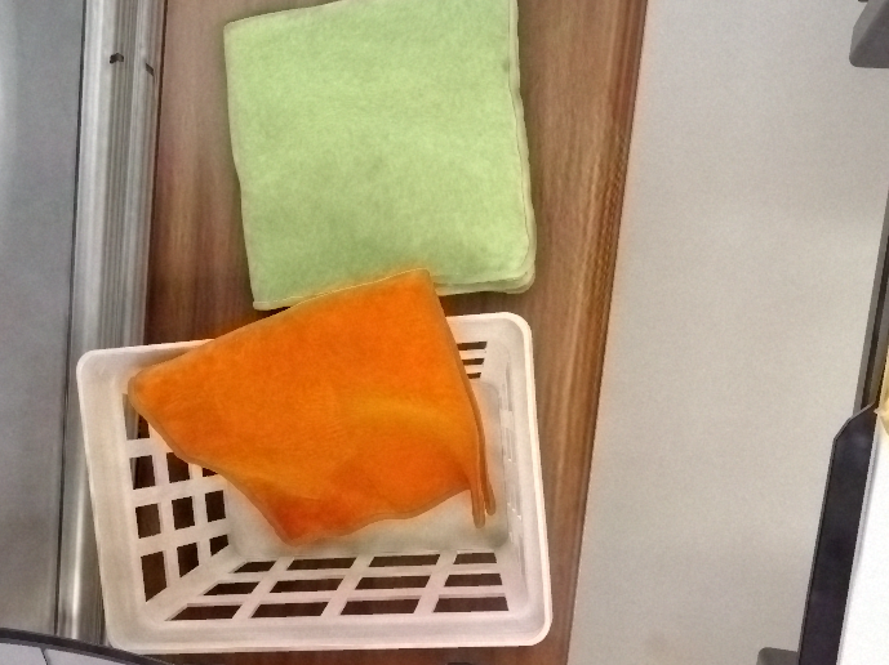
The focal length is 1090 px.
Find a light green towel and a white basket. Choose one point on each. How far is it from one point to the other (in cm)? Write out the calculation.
Light green towel: at (426, 96), depth ~ 37.1 cm
White basket: at (520, 554), depth ~ 35.3 cm
Gap across the image ~ 15.8 cm
Depth gap = 37.1 - 35.3 = 1.8 cm
Total distance = sqrt(gap across the image**2 + depth gap**2) = sqrt(15.8**2 + 1.8**2) = 15.9 cm
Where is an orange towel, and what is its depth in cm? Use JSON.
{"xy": [315, 449], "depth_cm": 36.2}
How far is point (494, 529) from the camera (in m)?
0.392
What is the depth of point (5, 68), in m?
0.329
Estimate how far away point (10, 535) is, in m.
0.360
